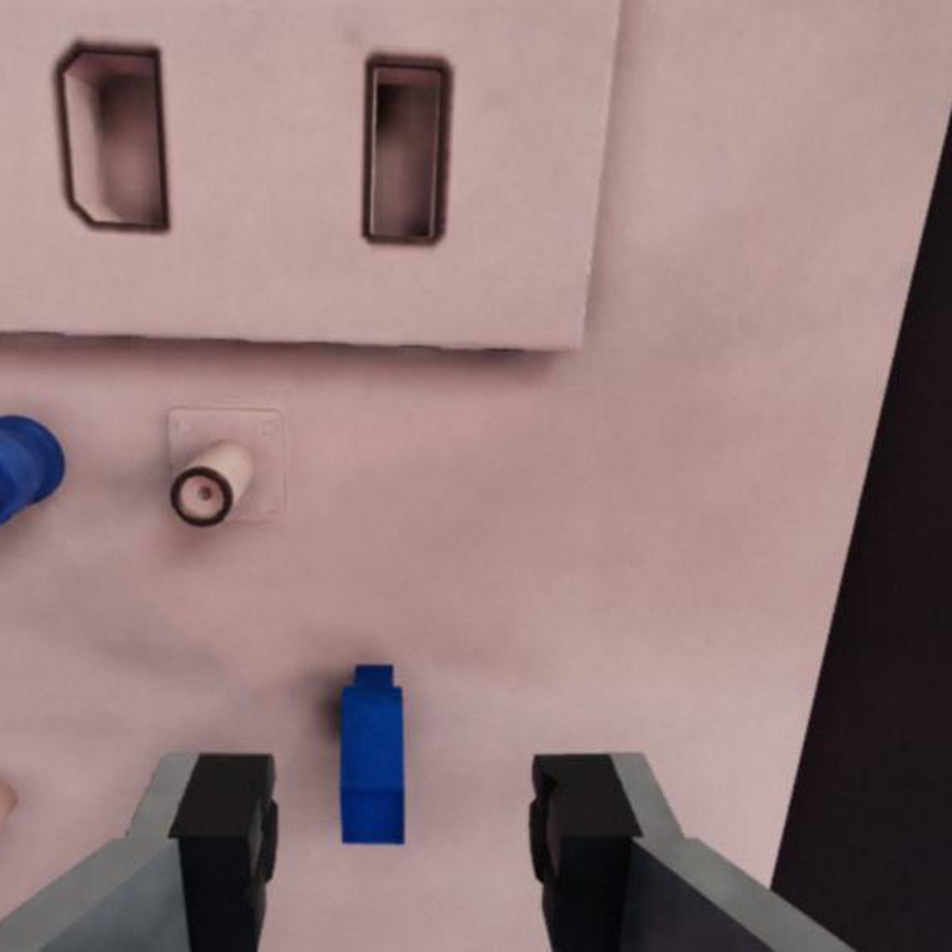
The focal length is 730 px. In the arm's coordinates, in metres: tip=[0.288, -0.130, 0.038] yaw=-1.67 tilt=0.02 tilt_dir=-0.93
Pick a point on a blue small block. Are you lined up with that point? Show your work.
Blue small block: pixel (367, 696)
Spot straight below the gripper: (402, 727)
Gap right in the image ≈ -0.005 m
Gap up in the image ≈ 0.008 m
Image right, in the arm's axes = (cos(yaw), sin(yaw)) = (cos(-1.67), sin(-1.67)) = (-0.099, -0.995)
Image up, in the arm's axes = (-sin(yaw), cos(yaw)) = (0.995, -0.099)
Move = gap right × image right + gap up × image up = -0.005 × (-0.099, -0.995) + 0.008 × (0.995, -0.099) = (0.008, 0.004) m
Target = tip + move = (0.288, -0.130) + (0.008, 0.004) = (0.296, -0.126) m
Length of the move = √(0.008² + 0.004²) = 0.009 m
Lined up (within 0.02 m)? 0.009 < 0.02, so yes
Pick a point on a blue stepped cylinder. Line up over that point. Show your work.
Blue stepped cylinder: pixel (19, 453)
Spot straight below the gripper: (402, 727)
Gap right in the image ≈ -0.053 m
Gap up in the image ≈ 0.046 m
Image right, in the arm's axes = (cos(yaw), sin(yaw)) = (cos(-1.67), sin(-1.67)) = (-0.099, -0.995)
Image up, in the arm's axes = (-sin(yaw), cos(yaw)) = (0.995, -0.099)
Move = gap right × image right + gap up × image up = -0.053 × (-0.099, -0.995) + 0.046 × (0.995, -0.099) = (0.051, 0.048) m
Target = tip + move = (0.288, -0.130) + (0.051, 0.048) = (0.339, -0.082) m
Length of the move = √(0.051² + 0.048²) = 0.070 m
Lined up to begin with (within 0.02 m)? 0.070 ≥ 0.02, so no
